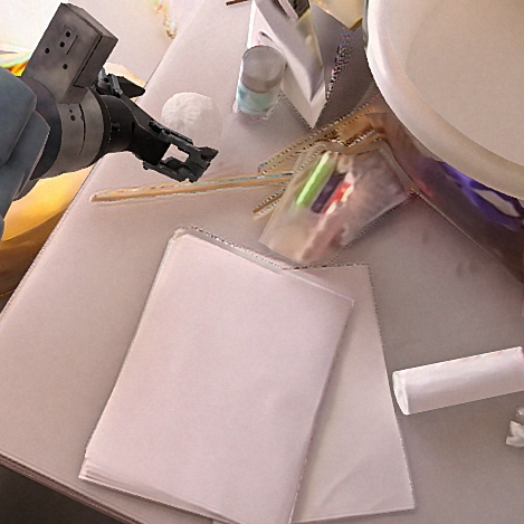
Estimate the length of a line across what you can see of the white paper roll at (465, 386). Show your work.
Physical size ≈ 4.2 cm
Edge pixels: (460, 358), (468, 402)
Apparent size = √((468 - 460)² + (402 - 358)²) = 45 px
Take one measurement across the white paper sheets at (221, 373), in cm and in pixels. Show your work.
Physical size ≈ 24.5 cm
Edge pixels: (181, 508), (255, 263)
Apparent size = √((255 - 181)² + (508 - 263)²) = 256 px
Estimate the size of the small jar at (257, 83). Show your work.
Physical size ≈ 8.0 cm
Edge pixels: (250, 116), (267, 45)
Apparent size = √((267 - 250)² + (116 - 45)²) = 73 px
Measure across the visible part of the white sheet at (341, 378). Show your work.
Physical size ≈ 24.3 cm
Edge pixels: (335, 267), (350, 517)
Apparent size = √((350 - 335)² + (517 - 267)²) = 250 px
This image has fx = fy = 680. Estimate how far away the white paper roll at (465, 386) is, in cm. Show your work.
Depth = focal length · physical size / apparent size = 680 · 4.2 / 45 = 63.5 cm
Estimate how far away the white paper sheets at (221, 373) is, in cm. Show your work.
Depth = focal length · physical size / apparent size = 680 · 24.5 / 256 = 65.1 cm
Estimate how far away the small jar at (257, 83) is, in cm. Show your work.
Depth = focal length · physical size / apparent size = 680 · 8.0 / 73 = 74.5 cm
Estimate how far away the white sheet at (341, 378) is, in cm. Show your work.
Depth = focal length · physical size / apparent size = 680 · 24.3 / 250 = 66.1 cm
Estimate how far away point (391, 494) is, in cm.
62.5
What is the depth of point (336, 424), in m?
0.645
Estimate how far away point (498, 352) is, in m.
0.664
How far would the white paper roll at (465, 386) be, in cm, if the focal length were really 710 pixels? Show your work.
Depth = focal length · physical size / apparent size = 710 · 4.2 / 45 = 66.3 cm
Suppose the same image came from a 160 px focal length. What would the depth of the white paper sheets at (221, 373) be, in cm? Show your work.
Depth = focal length · physical size / apparent size = 160 · 24.5 / 256 = 15.3 cm
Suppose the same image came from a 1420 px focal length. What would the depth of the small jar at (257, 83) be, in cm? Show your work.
Depth = focal length · physical size / apparent size = 1420 · 8.0 / 73 = 155.6 cm
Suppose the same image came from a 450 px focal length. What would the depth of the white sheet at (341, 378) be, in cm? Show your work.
Depth = focal length · physical size / apparent size = 450 · 24.3 / 250 = 43.7 cm
